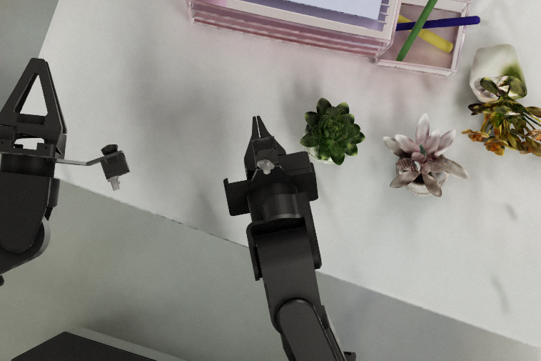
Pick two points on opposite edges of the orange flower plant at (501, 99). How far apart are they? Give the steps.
True size ≈ 13.3 cm
Edge pixels: (501, 44), (501, 155)
Size in pixels = 155 − 44 = 111 px
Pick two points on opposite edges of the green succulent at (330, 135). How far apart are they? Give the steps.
True size ≈ 6.4 cm
Edge pixels: (316, 112), (345, 158)
Size in pixels = √((345 − 316)² + (158 − 112)²) = 54 px
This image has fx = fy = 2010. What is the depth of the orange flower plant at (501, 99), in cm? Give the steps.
Depth = focal length × true size / size in pixels = 2010 × 13.3 / 111 = 240.8 cm
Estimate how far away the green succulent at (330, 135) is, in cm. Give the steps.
Depth = focal length × true size / size in pixels = 2010 × 6.4 / 54 = 238.2 cm
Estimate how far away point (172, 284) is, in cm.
315.6
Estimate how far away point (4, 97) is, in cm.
318.9
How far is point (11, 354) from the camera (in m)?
3.157
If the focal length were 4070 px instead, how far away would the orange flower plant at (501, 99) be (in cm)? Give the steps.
Depth = focal length × true size / size in pixels = 4070 × 13.3 / 111 = 487.7 cm
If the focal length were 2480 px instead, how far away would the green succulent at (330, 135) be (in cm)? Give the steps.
Depth = focal length × true size / size in pixels = 2480 × 6.4 / 54 = 293.9 cm
